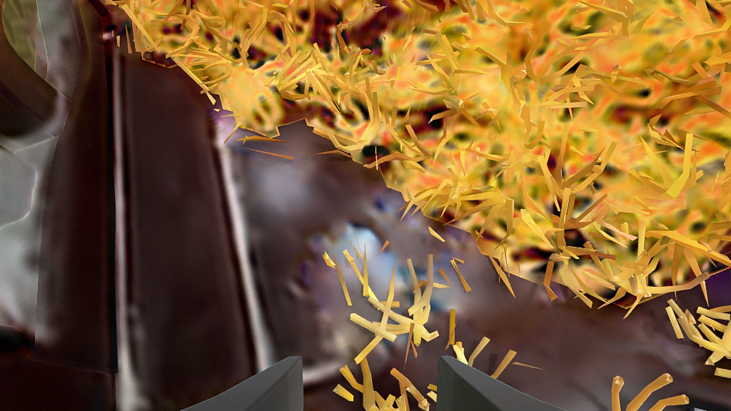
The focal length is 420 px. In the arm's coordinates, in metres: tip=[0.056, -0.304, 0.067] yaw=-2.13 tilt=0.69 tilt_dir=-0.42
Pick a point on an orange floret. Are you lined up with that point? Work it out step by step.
Orange floret: pixel (638, 402)
Going straight down, the gripper lands at: (381, 391)
Offset right in the picture ≈ 0.068 m
Offset up in the picture ≈ -0.003 m
Picture right, in the arm's axes = (cos(yaw), sin(yaw)) = (cos(-2.13), sin(-2.13)) = (-0.531, -0.848)
Picture up, in the arm's axes = (-sin(yaw), cos(yaw)) = (0.848, -0.531)
Move = offset right × picture right + offset up × picture up = 0.068 × (-0.531, -0.848) + (-0.003) × (0.848, -0.531) = (-0.039, -0.056) m
Target = tip + move = (0.056, -0.304) + (-0.039, -0.056) = (0.017, -0.360) m
Distance to move = √((-0.039)² + (-0.056)²) = 0.068 m
Lined up (within 0.02 m)? 0.068 ≥ 0.02, so no
